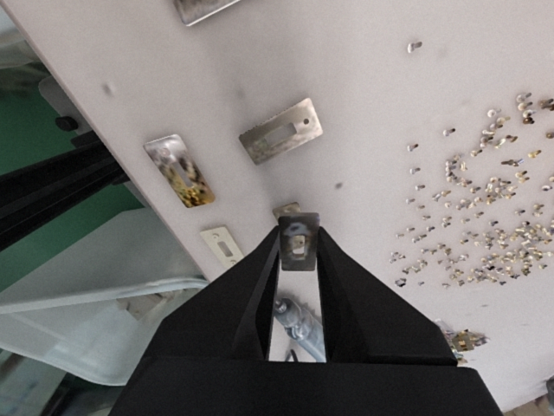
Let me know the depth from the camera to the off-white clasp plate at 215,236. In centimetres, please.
16
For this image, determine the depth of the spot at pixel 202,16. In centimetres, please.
9
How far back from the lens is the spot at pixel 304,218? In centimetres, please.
10
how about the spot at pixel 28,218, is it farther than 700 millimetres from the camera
no
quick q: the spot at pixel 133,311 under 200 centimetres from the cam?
yes
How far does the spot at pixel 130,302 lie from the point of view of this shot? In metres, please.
0.97
